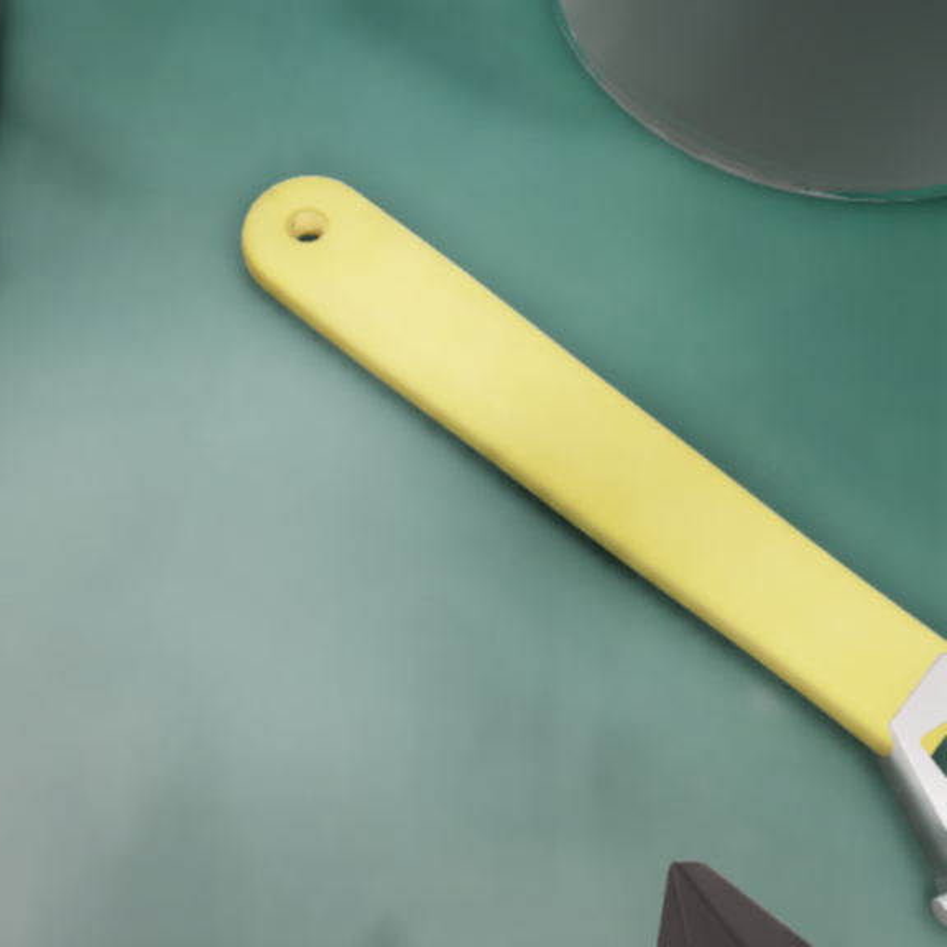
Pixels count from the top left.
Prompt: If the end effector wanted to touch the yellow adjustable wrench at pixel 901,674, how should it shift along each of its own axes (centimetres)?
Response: 9.2 cm to the right, 2.3 cm down, 7.3 cm forward.

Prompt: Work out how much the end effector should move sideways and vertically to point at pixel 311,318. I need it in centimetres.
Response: 0.2 cm to the right, 1.7 cm up.

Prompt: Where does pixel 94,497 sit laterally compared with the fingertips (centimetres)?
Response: 3.6 cm to the left.

